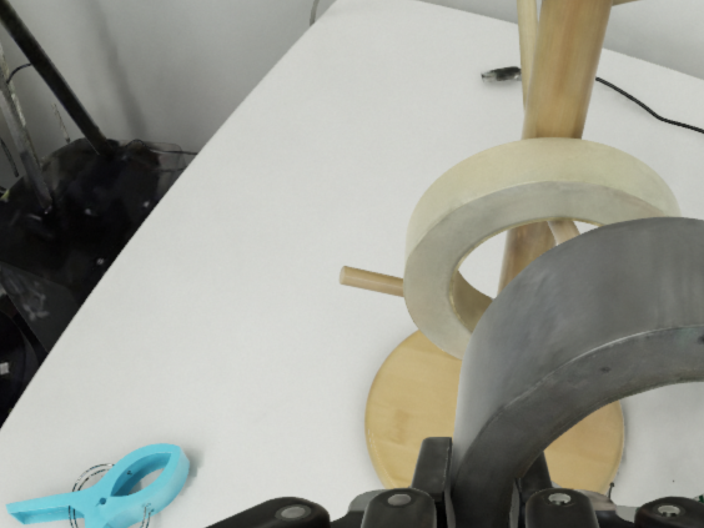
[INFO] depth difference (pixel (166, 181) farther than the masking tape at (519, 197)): 32.1 in
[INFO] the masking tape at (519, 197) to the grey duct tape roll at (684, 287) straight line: 5.1 in
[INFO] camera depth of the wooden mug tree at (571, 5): 8.9 in
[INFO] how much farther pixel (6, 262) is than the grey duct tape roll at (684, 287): 34.3 in
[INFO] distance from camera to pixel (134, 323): 21.3 in
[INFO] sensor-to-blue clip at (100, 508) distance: 16.9 in
